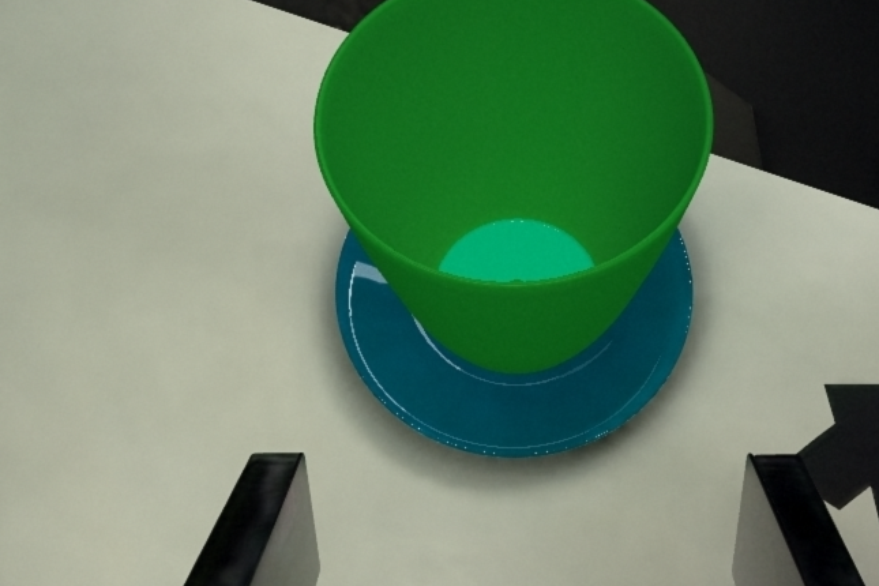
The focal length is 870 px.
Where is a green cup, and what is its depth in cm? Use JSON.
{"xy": [474, 81], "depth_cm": 20.9}
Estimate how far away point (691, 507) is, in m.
0.23
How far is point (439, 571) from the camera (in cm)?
22.1
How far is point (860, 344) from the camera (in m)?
0.24
